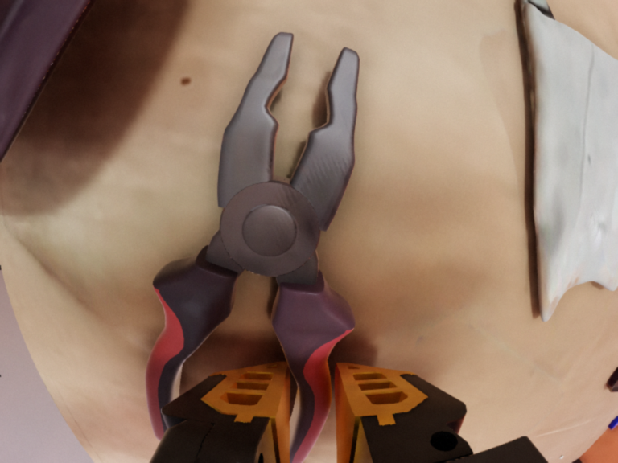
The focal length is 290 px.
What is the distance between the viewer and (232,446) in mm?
40

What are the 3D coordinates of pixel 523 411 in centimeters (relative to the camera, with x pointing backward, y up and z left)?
(-14.8, -13.8, -16.4)

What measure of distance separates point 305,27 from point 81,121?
8.8cm

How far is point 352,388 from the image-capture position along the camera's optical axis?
0.245 ft

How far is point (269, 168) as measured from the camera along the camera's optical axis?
7.3 cm

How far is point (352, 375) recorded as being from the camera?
9.0 cm

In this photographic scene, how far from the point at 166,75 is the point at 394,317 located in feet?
0.40

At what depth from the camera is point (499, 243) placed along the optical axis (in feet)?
0.33

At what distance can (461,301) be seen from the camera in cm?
10.9

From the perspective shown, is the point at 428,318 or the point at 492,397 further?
the point at 492,397

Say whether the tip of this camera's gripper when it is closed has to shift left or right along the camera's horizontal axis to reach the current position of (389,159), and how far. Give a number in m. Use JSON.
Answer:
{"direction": "right", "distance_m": 0.025}

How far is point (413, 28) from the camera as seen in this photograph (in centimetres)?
7.6

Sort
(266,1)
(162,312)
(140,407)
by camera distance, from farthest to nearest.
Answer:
(140,407)
(162,312)
(266,1)

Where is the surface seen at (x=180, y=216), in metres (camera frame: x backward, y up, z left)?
(-0.094, 0.005, 0.044)

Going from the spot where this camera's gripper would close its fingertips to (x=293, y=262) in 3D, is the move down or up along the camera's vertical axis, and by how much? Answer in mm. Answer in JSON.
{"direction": "up", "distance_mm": 54}

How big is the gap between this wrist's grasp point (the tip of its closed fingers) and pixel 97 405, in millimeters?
151

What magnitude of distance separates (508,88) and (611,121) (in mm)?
70

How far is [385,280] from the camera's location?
104mm

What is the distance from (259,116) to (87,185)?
0.252ft

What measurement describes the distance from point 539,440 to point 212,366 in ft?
1.09

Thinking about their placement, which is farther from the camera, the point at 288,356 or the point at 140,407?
the point at 140,407

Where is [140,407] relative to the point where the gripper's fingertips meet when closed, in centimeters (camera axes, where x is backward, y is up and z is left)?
(-1.4, -4.1, 10.1)

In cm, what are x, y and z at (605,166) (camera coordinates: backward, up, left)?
(-8.2, 3.0, -13.9)

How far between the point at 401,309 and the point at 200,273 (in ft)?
0.25

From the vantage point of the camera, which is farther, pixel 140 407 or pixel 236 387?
pixel 140 407

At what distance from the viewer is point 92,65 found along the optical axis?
0.07 meters

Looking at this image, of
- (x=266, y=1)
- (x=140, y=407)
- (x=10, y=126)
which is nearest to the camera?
(x=10, y=126)
